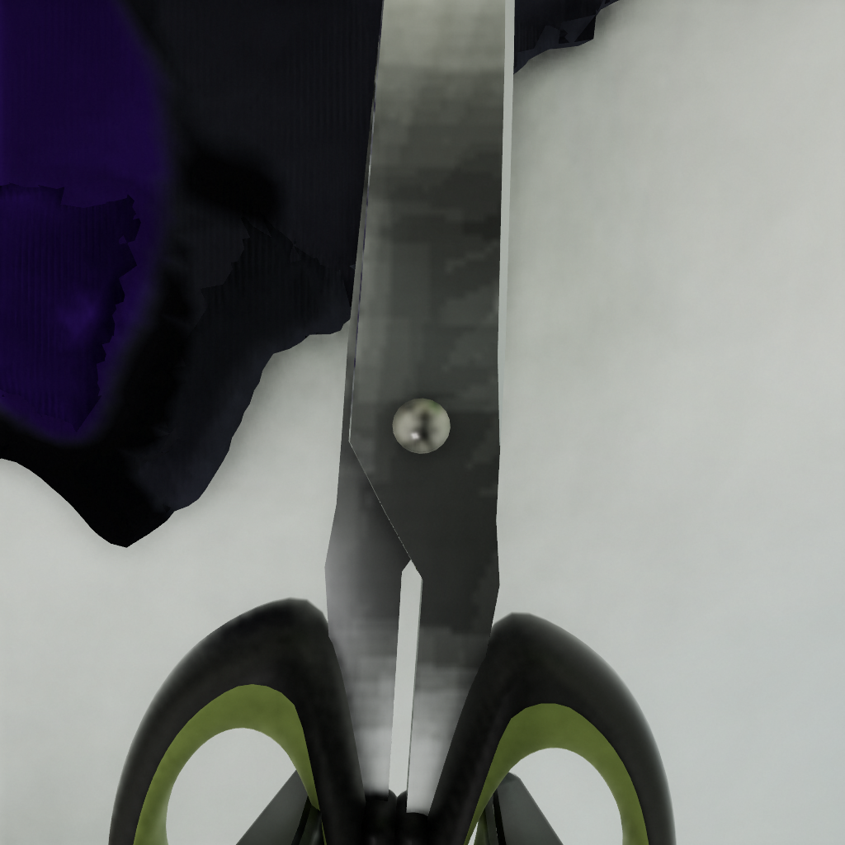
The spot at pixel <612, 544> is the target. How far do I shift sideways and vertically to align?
4.0cm to the right; 0.6cm up
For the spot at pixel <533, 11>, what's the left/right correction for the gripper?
1.7cm to the right
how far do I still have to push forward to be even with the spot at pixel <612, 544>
About 5.9cm
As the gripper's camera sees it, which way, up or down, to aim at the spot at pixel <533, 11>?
Up
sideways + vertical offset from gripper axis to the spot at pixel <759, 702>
7.6cm to the right; 3.4cm down
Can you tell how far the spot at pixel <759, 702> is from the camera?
About 16.1cm
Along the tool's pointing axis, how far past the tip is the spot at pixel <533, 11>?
About 3.6cm
